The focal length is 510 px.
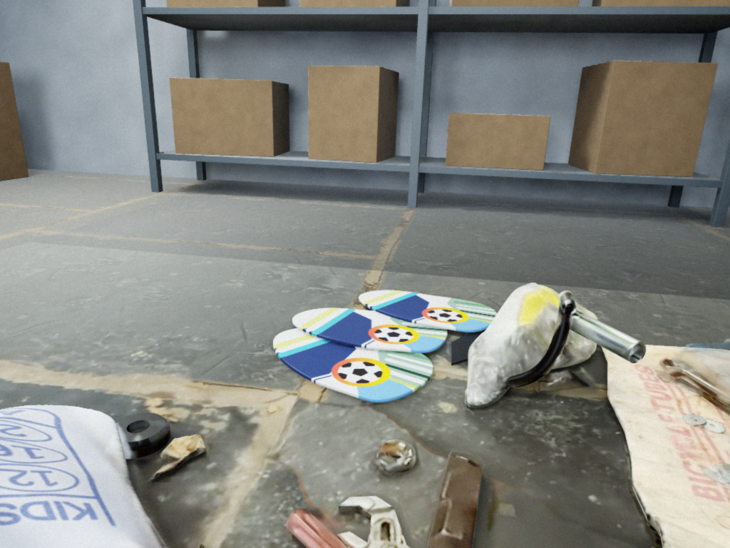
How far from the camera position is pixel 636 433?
596mm

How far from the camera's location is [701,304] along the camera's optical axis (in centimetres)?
106.0

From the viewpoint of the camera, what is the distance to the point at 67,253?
4.179 feet

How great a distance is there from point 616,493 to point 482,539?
0.534ft

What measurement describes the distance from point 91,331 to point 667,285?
1.196 metres

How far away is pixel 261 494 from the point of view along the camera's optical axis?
504 millimetres

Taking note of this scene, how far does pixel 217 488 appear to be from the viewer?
20.12 inches

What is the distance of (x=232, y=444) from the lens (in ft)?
1.897

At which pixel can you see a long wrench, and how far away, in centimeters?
(664, 364), 72.5 centimeters

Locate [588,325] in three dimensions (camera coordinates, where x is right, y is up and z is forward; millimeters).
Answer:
(266, -62, 607)

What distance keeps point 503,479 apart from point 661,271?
3.209 ft

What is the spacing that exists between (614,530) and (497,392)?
0.221 meters

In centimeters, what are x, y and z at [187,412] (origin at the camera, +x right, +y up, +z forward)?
(-22.1, -17.2, 63.4)

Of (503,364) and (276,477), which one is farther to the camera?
(503,364)

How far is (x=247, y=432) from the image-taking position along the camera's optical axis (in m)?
0.600

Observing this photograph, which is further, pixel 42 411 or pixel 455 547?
pixel 42 411

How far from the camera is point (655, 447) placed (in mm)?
573

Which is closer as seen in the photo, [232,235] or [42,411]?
[42,411]

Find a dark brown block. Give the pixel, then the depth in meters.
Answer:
(453, 531), 0.440 meters

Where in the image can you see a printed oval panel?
(336, 322)
